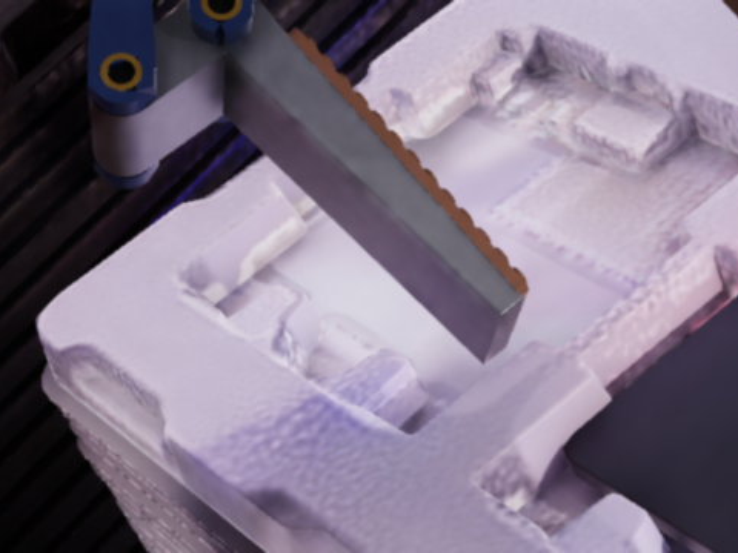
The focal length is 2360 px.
Quick one: depth of the spot at pixel column 475, row 453?
A: 135.8 centimeters
B: 58.4 centimeters
C: 89.1 centimeters
D: 38.3 centimeters
Answer:
D
What's the distance to the spot at pixel column 17, row 291 from the camera position?
A: 26.3 centimeters
B: 50.7 centimeters
Answer:
B
Guess how far the spot at pixel column 532, row 6 is from the lens.
A: 48.1 centimeters
B: 22.9 centimeters
Answer:
A
Estimate the camera's range to the spot at pixel column 183, row 506.
A: 24.9 centimeters
B: 42.1 centimeters
C: 14.7 centimeters
Answer:
B
Which of the two, the spot at pixel column 369, row 461 or the spot at pixel column 62, row 3, is further from the camera?
A: the spot at pixel column 62, row 3
B: the spot at pixel column 369, row 461
Answer:
A
distance from camera to the spot at pixel column 661, row 148?
A: 90.8 centimeters
B: 186.0 centimeters
C: 44.3 centimeters
Answer:
C
